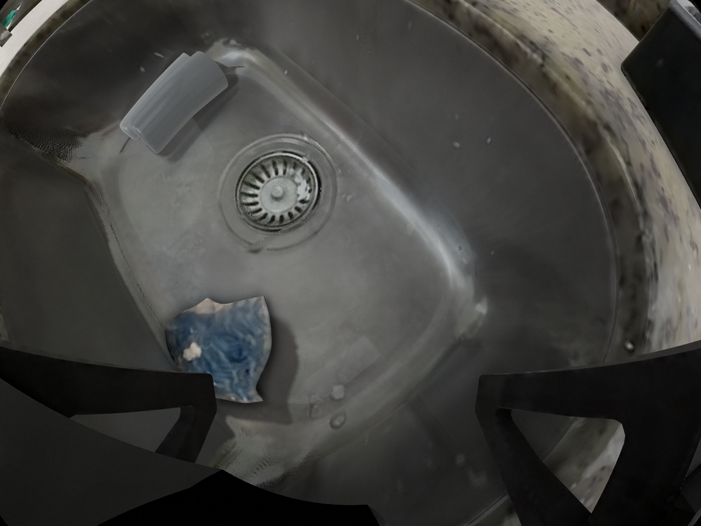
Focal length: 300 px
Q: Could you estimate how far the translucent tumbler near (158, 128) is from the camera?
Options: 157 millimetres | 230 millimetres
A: 230 millimetres
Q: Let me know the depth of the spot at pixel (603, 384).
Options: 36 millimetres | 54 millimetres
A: 36 millimetres
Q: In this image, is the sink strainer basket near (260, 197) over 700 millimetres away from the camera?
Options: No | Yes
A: No
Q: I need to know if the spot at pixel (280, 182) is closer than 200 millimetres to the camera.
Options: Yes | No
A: No
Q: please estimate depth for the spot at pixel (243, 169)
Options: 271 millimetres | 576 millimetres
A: 271 millimetres
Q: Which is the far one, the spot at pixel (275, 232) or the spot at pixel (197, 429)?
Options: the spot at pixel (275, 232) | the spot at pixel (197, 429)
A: the spot at pixel (275, 232)
